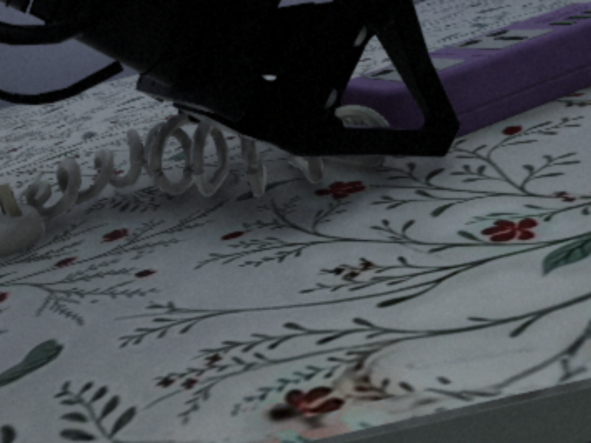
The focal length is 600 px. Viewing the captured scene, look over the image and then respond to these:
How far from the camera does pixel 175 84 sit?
0.22m

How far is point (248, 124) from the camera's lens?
205mm

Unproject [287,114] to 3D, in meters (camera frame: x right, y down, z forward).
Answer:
(-0.003, -0.032, 0.185)

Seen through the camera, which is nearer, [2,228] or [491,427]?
[491,427]

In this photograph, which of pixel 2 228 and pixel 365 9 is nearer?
pixel 365 9

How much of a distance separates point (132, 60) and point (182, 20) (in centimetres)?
2.5

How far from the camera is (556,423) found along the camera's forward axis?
5.14 inches

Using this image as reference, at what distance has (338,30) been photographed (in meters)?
0.18

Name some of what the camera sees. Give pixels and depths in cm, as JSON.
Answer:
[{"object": "purple power strip", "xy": [540, 70], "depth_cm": 28.6}]

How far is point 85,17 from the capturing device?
0.582 feet

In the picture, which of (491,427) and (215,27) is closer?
(491,427)

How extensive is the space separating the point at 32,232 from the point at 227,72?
13.2 centimetres

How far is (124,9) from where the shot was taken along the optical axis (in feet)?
0.63

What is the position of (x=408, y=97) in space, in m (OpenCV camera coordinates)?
(0.046, -0.051, 0.257)

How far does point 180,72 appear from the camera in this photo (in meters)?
0.21

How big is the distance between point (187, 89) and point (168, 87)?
0.02 metres

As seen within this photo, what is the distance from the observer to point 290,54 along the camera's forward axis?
0.20m

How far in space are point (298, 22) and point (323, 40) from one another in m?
0.02
